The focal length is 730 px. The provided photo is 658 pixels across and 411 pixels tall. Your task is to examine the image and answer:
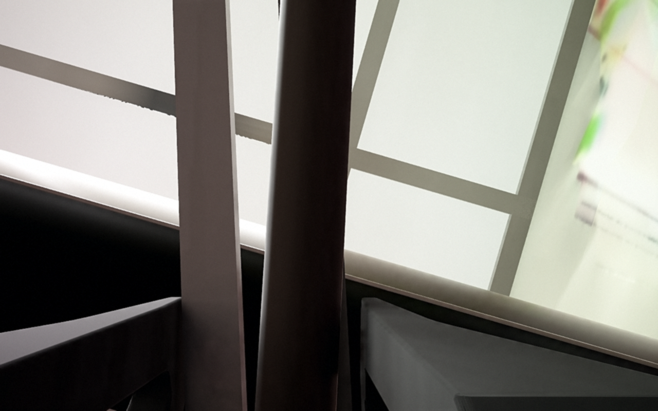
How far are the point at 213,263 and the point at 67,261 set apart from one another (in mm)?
263

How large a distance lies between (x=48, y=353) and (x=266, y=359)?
39 mm

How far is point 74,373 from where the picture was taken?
0.07 meters

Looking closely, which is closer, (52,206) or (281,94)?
(281,94)

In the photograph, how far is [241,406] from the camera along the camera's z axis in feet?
0.38

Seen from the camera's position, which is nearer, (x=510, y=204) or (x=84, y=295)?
(x=84, y=295)

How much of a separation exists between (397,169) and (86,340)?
171.8 cm

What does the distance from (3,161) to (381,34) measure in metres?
1.43

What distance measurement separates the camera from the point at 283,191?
4.08 inches

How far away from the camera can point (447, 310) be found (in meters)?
0.40

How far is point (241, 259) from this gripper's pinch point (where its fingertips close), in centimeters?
26.9

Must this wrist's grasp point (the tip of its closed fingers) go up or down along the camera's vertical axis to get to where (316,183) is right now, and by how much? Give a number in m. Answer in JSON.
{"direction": "up", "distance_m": 0.025}

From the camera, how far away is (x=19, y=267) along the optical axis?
0.35 meters

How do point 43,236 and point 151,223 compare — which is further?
point 151,223

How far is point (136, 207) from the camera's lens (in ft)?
1.39

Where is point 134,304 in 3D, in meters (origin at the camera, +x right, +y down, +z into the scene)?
(-0.093, 0.047, 0.347)

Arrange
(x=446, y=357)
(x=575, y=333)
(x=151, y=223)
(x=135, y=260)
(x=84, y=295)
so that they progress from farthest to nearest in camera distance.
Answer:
(x=575, y=333)
(x=151, y=223)
(x=135, y=260)
(x=84, y=295)
(x=446, y=357)

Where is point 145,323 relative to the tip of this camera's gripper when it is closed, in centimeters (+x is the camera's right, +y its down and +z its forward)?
(-1.5, -0.6, -2.8)

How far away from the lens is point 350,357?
0.35 m

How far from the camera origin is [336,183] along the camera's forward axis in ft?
0.34

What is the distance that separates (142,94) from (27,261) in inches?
58.43

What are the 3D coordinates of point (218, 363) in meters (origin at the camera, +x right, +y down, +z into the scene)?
(-0.018, 0.025, 0.116)

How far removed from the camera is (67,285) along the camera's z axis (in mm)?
347

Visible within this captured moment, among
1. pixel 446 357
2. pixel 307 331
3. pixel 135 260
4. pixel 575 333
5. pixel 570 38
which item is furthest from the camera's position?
pixel 570 38

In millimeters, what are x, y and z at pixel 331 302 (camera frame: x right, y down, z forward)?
(0, 14, 103)

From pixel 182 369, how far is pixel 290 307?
30 mm

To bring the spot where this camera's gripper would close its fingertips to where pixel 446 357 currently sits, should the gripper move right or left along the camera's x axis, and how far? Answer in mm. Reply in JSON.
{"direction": "right", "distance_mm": 20}
